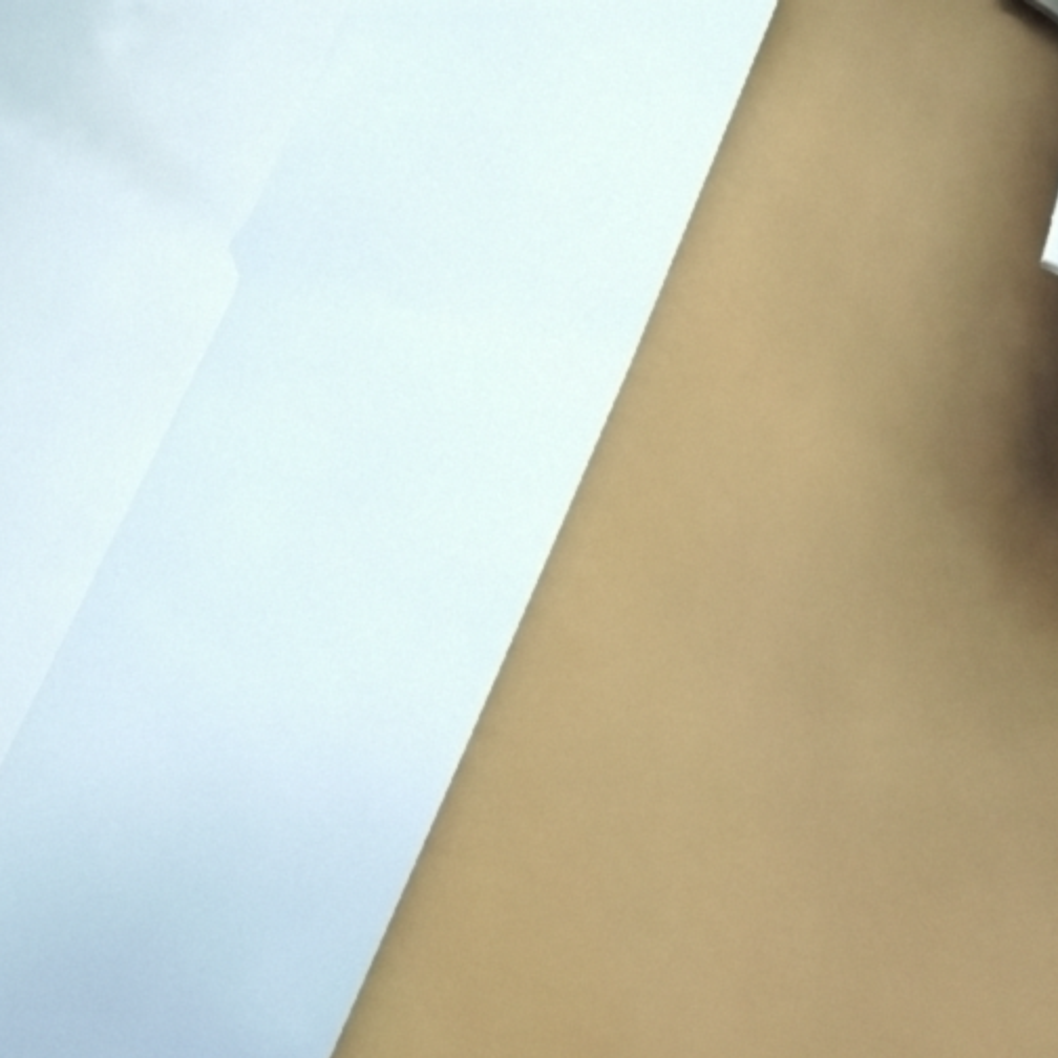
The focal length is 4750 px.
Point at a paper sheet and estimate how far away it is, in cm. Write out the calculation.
Pixel: (488, 322)
Endpoints: (35, 696), (415, 860)
Span in pixels = √((415 − 35)² + (860 − 696)²) = 414 px
Real span ≈ 3.9 cm
Distance from the camera = focal length × real span / span in pixels = 4750 × 3.9 / 414 = 44.7 cm
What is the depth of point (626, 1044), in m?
0.422
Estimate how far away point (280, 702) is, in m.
0.435
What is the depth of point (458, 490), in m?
0.448
